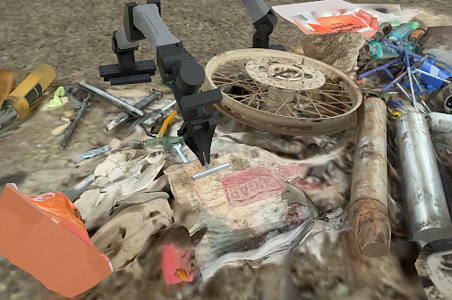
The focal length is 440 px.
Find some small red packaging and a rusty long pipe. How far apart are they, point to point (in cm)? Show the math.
Small red packaging: at (180, 246), depth ≈ 100.2 cm
Rusty long pipe: at (370, 235), depth ≈ 96.4 cm
Difference across the image ≈ 42.2 cm
Depth difference = 100.2 - 96.4 = 3.8 cm
Straight-line distance = √(difference across the image² + depth difference²) = √(42.2² + 3.8²) = 42.4 cm
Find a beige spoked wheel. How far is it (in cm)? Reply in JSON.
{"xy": [271, 96], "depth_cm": 136.3}
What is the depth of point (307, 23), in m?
1.672
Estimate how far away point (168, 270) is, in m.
0.961
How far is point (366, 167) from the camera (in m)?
1.114
